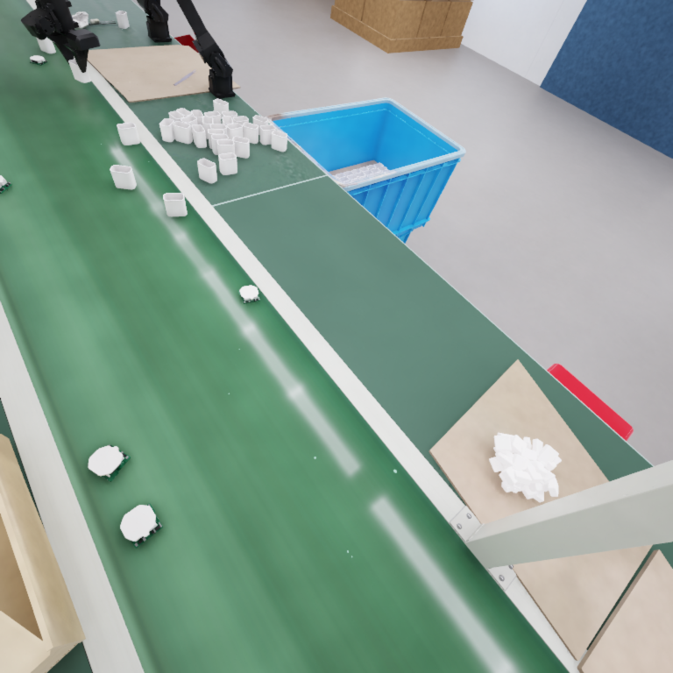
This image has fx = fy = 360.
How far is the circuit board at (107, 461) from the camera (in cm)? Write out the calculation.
Actual size ≈ 4.1 cm
Opposite edges: (95, 452), (119, 470)
Apparent size = √((119 - 95)² + (470 - 452)²) = 30 px
Depth = focal length · actual size / apparent size = 360 · 4.1 / 30 = 49.2 cm
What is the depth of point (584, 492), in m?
0.364
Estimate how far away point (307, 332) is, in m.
0.697
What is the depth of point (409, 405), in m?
0.643
